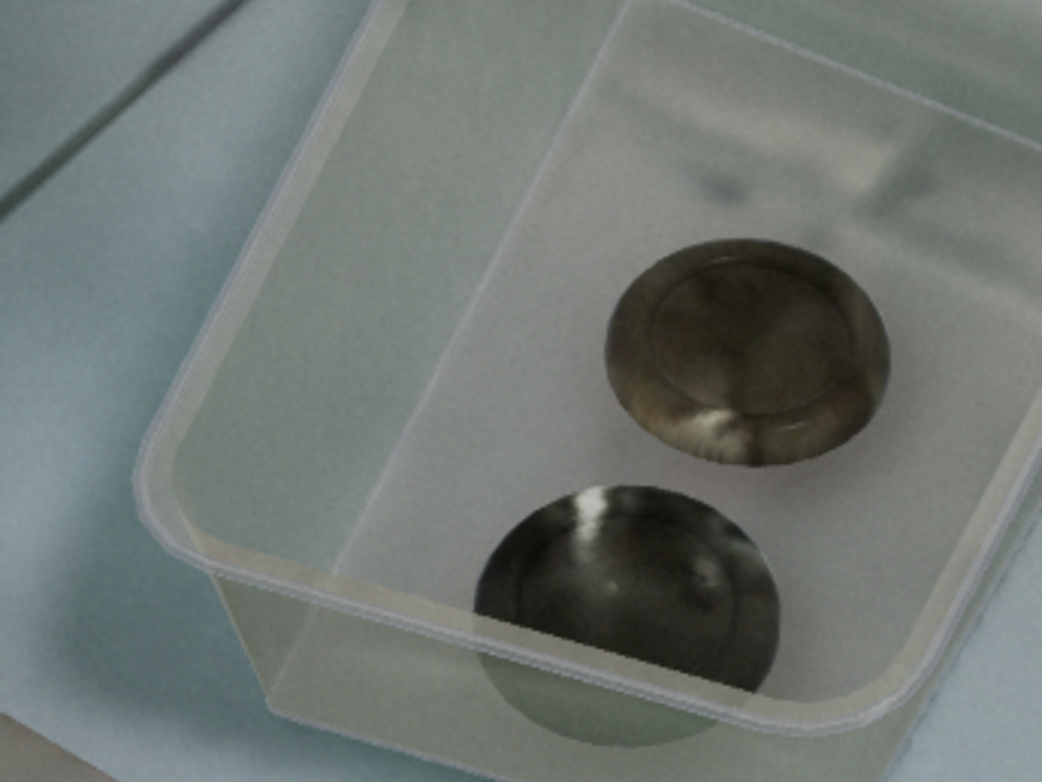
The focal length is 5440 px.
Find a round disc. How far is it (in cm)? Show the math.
Location: (807, 366)
Opposite edges: (604, 353), (890, 353)
Size in the image = 890 - 604 = 286 px
True size ≈ 4.3 cm
Distance from the camera = focal length * true size / size in the image = 5440 * 4.3 / 286 = 81.8 cm
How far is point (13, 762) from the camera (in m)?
0.635
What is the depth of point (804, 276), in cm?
81.8
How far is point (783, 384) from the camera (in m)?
0.802
